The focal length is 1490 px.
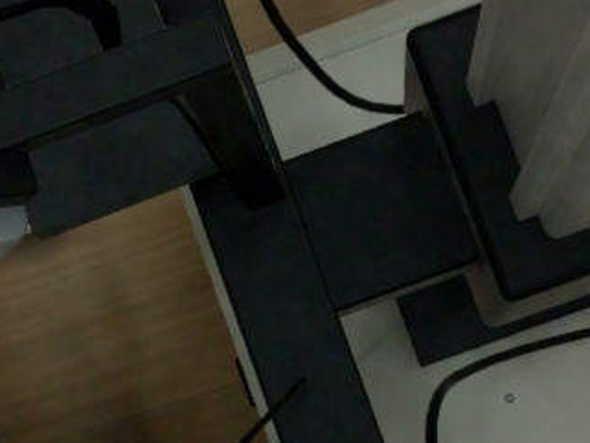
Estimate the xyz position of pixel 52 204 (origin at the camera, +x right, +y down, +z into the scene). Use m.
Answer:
(-0.146, -0.010, 0.892)

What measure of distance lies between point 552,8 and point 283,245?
32.7 centimetres

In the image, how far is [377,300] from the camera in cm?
92.2

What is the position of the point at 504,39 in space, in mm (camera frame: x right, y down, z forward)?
(101, -87, 730)

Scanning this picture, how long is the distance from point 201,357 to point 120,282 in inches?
5.21

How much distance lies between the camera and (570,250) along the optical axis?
0.841 m

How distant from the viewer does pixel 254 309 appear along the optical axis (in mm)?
905

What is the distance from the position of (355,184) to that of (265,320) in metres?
0.100

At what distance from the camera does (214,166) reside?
35.32 inches

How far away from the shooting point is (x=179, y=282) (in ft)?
5.738

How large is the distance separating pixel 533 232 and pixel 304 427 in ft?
0.594

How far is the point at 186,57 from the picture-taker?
604 millimetres

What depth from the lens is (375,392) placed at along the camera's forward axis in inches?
51.48

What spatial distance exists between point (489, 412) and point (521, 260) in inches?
18.95

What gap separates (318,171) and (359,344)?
1.387 ft

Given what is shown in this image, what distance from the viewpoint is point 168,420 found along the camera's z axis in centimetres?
172.4

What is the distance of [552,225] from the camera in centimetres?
81.5

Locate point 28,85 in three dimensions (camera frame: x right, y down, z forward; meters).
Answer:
(-0.108, -0.055, 0.606)
